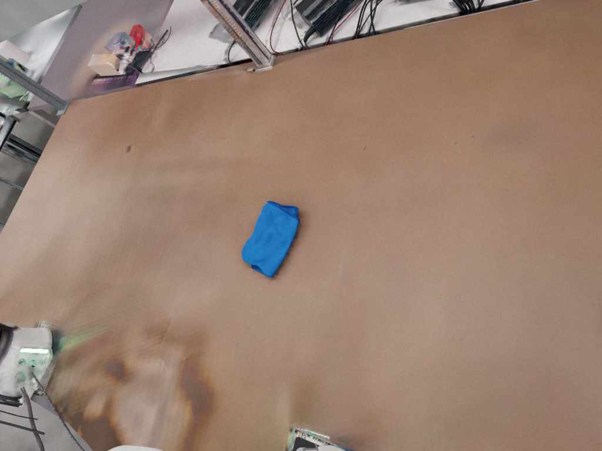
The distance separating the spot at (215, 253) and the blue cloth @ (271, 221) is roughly 19cm.
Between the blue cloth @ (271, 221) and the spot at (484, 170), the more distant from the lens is the blue cloth @ (271, 221).
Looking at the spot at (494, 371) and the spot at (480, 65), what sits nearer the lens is the spot at (494, 371).
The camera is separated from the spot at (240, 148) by 118cm.
